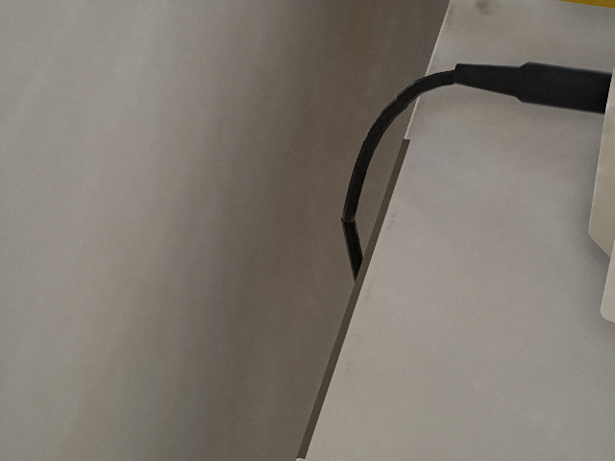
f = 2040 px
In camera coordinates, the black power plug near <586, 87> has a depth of 415 millimetres.
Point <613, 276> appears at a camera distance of 373 millimetres.
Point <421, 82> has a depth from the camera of 430 millimetres.
